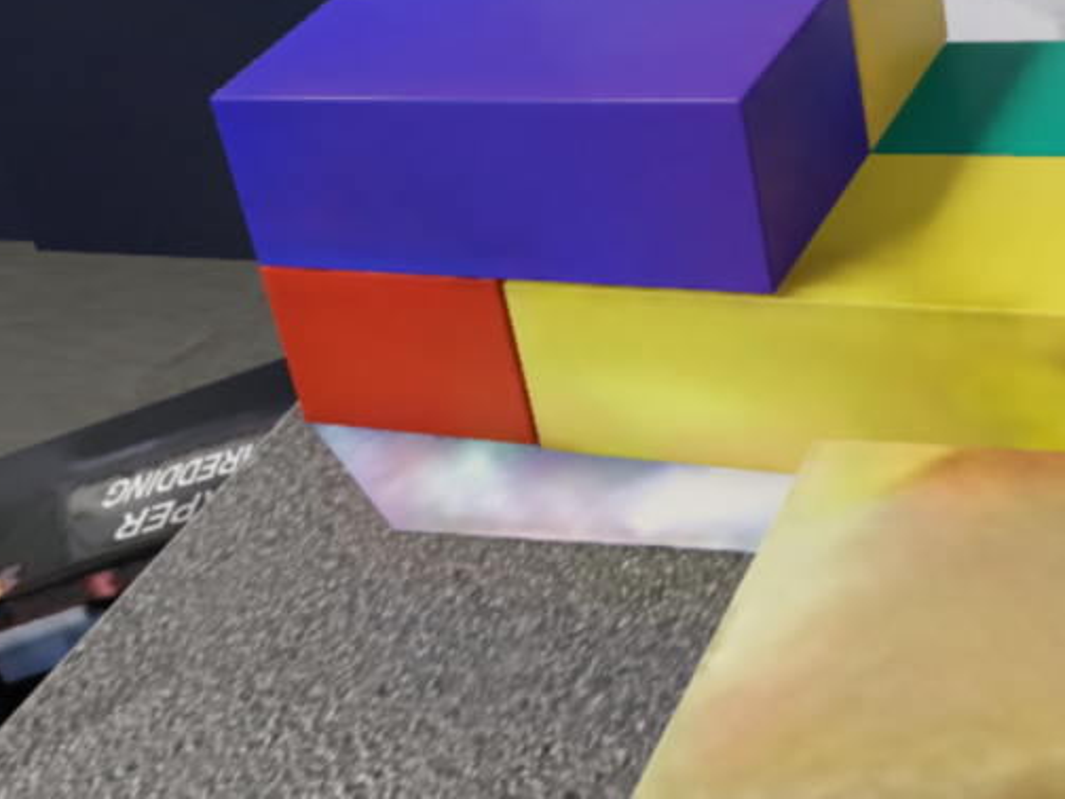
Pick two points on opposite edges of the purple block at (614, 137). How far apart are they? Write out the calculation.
True size ≈ 21.1 cm
Endpoints: (224, 148), (866, 131)
Apparent size = √((866 - 224)² + (148 - 131)²) = 642 px
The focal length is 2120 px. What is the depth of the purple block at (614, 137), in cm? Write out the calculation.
Depth = focal length · true size / apparent size = 2120 · 21.1 / 642 = 69.7 cm
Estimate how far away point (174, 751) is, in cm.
62.2
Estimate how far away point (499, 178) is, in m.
0.665
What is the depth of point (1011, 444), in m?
0.624
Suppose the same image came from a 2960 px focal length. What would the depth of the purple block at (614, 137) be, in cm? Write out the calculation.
Depth = focal length · true size / apparent size = 2960 · 21.1 / 642 = 97.3 cm
